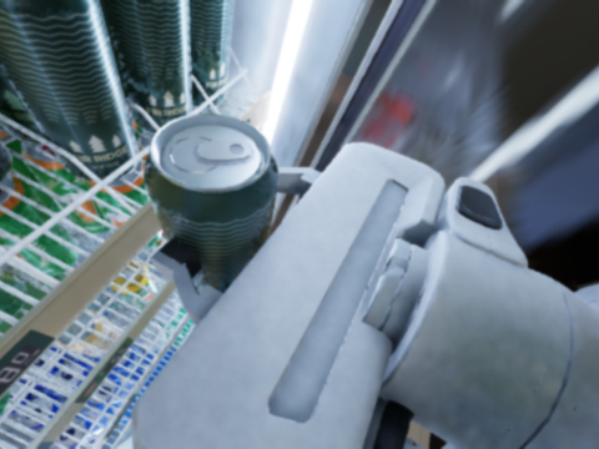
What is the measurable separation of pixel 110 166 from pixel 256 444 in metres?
0.263

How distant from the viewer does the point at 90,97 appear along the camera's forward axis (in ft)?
0.650

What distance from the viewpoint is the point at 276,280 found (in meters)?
0.122

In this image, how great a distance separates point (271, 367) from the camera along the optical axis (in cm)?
10.0

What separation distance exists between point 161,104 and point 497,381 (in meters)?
0.332

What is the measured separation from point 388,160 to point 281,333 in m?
0.133

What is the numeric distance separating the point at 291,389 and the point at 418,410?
5.1 centimetres

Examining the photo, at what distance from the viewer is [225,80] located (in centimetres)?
34.6

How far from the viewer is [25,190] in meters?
0.287

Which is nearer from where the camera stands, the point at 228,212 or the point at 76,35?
the point at 228,212

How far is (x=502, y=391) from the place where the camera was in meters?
0.088

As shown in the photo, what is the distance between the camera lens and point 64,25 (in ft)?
0.523

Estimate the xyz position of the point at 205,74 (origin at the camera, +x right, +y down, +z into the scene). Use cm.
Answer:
(-10.9, -17.6, 31.8)

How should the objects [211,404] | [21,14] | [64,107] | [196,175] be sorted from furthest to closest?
1. [64,107]
2. [21,14]
3. [196,175]
4. [211,404]

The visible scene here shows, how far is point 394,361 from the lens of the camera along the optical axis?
103mm

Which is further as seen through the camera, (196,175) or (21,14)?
(21,14)

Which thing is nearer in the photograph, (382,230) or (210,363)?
(210,363)

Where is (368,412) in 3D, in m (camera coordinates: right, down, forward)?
(0.025, 0.066, 0.094)

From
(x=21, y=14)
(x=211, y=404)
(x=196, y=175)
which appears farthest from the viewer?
(x=21, y=14)

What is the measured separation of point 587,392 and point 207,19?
0.368 meters

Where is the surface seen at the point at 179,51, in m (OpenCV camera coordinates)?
(-0.108, -0.157, 0.248)

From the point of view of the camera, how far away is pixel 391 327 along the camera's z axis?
0.110 meters

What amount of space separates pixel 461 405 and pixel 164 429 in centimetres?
10.0
